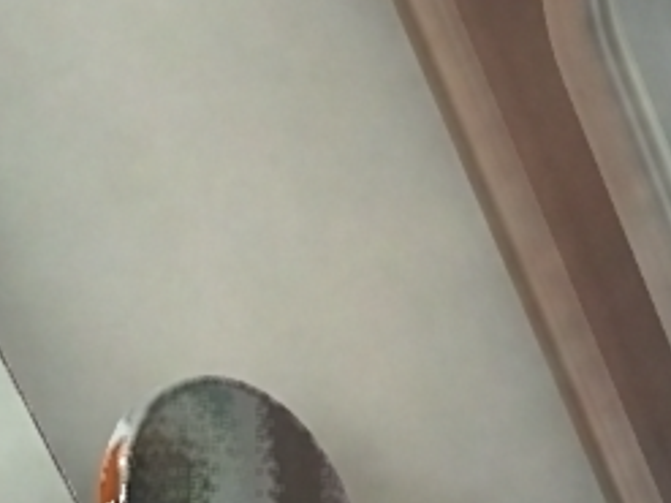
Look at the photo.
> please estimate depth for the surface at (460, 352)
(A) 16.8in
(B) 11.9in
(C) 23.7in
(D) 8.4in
(B) 11.9in
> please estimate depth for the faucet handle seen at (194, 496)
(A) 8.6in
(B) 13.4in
(A) 8.6in
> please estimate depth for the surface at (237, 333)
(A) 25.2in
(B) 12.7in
(B) 12.7in
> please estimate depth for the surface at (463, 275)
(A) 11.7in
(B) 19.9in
(A) 11.7in
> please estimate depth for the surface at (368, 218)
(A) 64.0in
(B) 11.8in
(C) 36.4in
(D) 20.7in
(B) 11.8in
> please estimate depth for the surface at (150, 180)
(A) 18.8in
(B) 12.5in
(B) 12.5in
